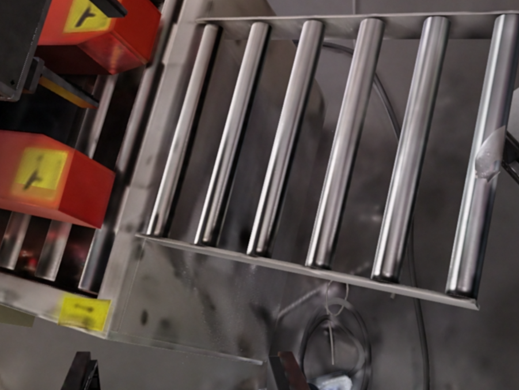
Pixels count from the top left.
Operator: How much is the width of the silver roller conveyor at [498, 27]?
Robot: 35.3 centimeters
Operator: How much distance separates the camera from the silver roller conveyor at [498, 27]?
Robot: 59.2 centimeters
